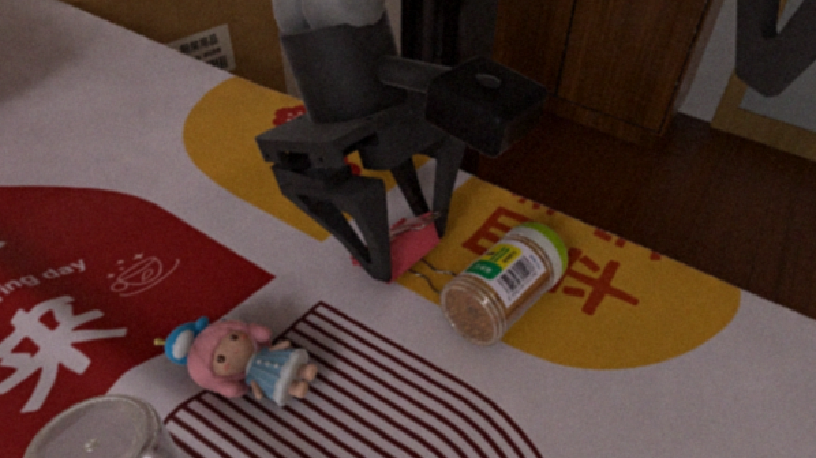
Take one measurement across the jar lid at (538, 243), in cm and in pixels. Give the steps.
Physical span ≈ 4.0 cm
Endpoints: (520, 223), (563, 272)
Span in the image = √((563 - 520)² + (272 - 223)²) = 65 px
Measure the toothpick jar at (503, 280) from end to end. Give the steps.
Physical span ≈ 6.8 cm
Endpoints: (454, 330), (538, 246)
Span in the image = √((538 - 454)² + (330 - 246)²) = 119 px
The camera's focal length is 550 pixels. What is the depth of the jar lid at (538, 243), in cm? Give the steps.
Distance = focal length × physical span / span in the image = 550 × 4.0 / 65 = 33.8 cm
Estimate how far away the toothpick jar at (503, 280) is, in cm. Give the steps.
Distance = focal length × physical span / span in the image = 550 × 6.8 / 119 = 31.4 cm
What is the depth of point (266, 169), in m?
0.41
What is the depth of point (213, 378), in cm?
25.7
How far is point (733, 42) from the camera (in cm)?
197.2
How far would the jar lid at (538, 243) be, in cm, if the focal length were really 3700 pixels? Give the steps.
Distance = focal length × physical span / span in the image = 3700 × 4.0 / 65 = 227.7 cm
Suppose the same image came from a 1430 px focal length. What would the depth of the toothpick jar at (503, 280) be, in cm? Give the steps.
Distance = focal length × physical span / span in the image = 1430 × 6.8 / 119 = 81.7 cm
